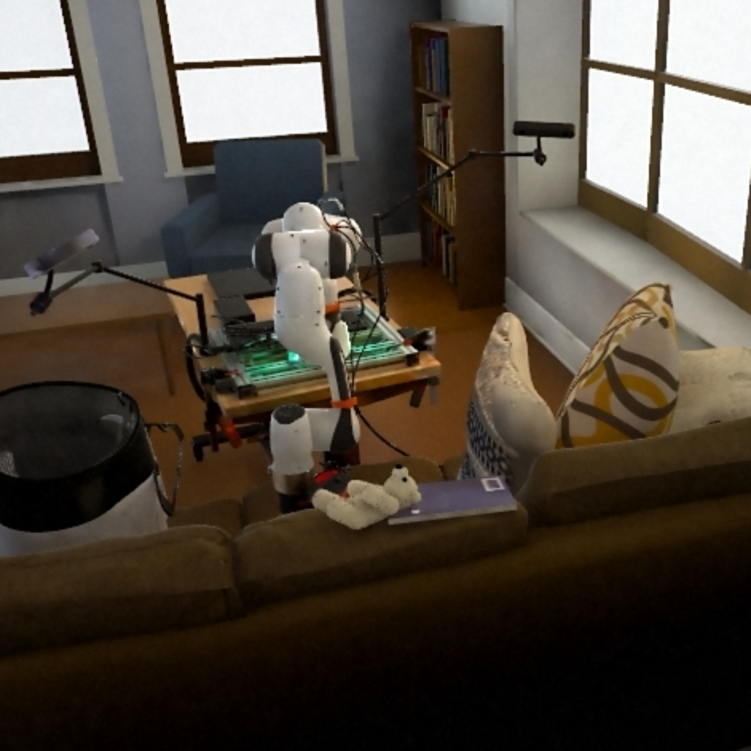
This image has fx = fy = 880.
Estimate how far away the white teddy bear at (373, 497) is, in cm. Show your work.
Real size ≈ 17.0 cm
Edge pixels: (326, 514), (415, 483)
Apparent size = sqrt((415 - 326)^2 + (514 - 483)^2) = 94 px
Depth = focal length * real size / apparent size = 880 * 17.0 / 94 = 159.1 cm
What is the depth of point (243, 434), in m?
3.454
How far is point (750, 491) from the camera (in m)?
1.760
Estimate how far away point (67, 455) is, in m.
1.954
